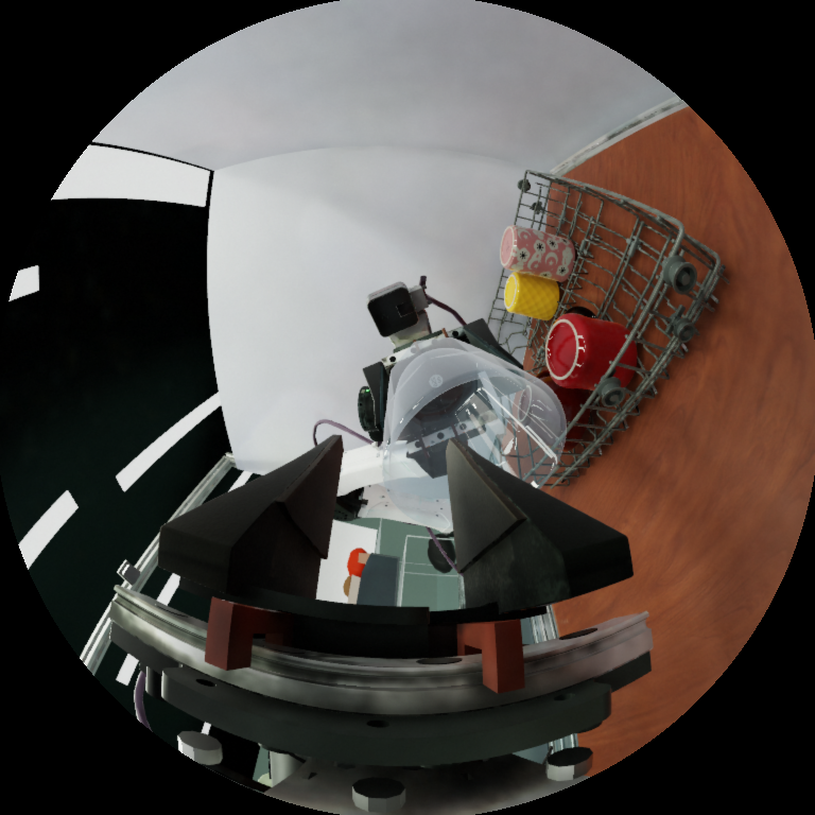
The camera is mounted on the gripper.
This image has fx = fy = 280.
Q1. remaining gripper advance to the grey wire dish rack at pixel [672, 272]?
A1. 0.065 meters.

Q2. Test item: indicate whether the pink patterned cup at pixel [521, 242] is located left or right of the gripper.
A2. Right.

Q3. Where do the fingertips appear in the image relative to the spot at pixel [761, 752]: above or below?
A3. Above.

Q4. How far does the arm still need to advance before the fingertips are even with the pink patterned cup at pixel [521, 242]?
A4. 0.376 meters.

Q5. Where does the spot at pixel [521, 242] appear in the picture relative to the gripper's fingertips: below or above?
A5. Above.

